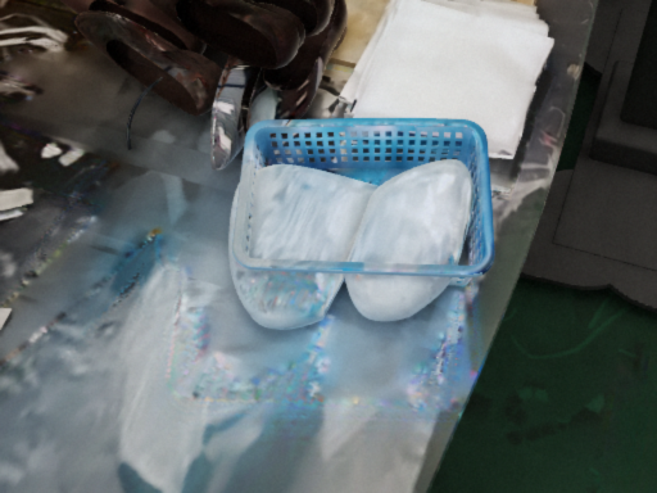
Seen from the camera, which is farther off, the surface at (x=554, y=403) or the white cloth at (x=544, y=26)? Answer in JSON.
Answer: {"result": "surface at (x=554, y=403)"}
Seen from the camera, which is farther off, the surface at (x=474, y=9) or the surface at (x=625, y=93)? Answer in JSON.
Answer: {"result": "surface at (x=625, y=93)"}
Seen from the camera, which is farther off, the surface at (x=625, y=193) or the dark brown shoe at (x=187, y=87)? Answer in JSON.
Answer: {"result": "surface at (x=625, y=193)"}
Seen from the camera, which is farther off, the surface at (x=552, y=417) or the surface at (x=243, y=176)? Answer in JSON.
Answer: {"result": "surface at (x=552, y=417)"}
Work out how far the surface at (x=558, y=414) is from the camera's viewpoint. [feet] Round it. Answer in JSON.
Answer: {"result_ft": 7}
